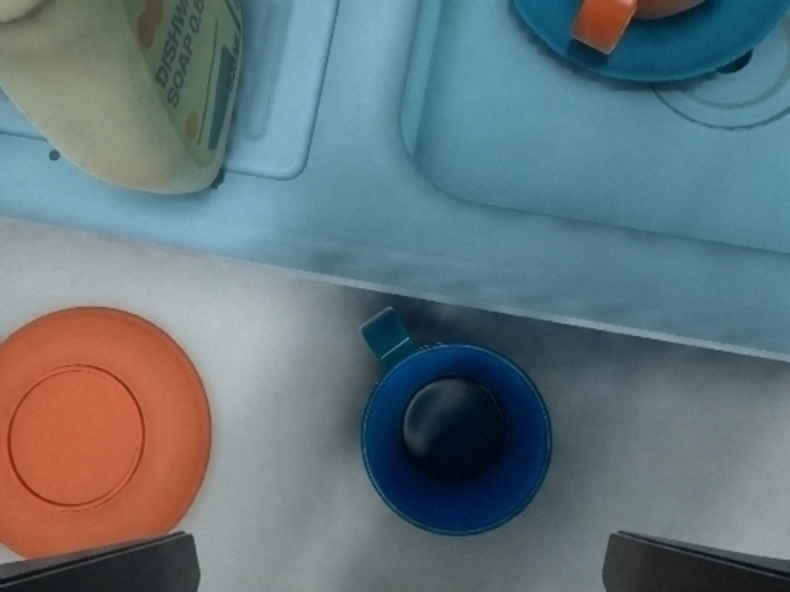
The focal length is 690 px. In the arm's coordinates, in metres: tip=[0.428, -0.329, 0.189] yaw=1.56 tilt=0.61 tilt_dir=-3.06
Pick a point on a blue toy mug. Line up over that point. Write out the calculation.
Blue toy mug: pixel (422, 423)
Going straight down, the gripper lands at: (418, 466)
Gap right in the image ~ 0.002 m
Gap up in the image ~ 0.015 m
Image right, in the arm's axes = (cos(yaw), sin(yaw)) = (cos(1.56), sin(1.56)) = (0.011, 1.000)
Image up, in the arm's axes = (-sin(yaw), cos(yaw)) = (-1.000, 0.011)
Move = gap right * image right + gap up * image up = 0.002 * (0.011, 1.000) + 0.015 * (-1.000, 0.011) = (-0.015, 0.002) m
New position = tip + move = (0.428, -0.329) + (-0.015, 0.002) = (0.413, -0.327) m
Distance to move = sqrt((-0.015)**2 + 0.002**2) = 0.015 m
Lined up before the move (within 0.02 m)? 0.015 < 0.02, so yes
